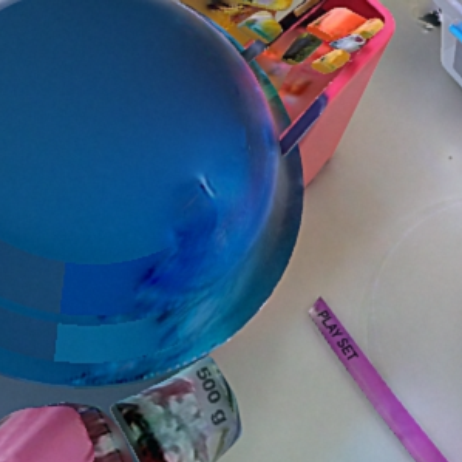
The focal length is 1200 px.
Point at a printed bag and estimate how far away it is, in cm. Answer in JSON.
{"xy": [180, 433], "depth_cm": 124.5}
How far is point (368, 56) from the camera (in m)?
1.395
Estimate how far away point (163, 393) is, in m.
1.266
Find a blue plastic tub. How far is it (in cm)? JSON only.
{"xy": [121, 263], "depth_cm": 116.0}
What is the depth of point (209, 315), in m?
1.264
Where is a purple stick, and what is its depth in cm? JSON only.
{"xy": [422, 441], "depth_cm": 146.7}
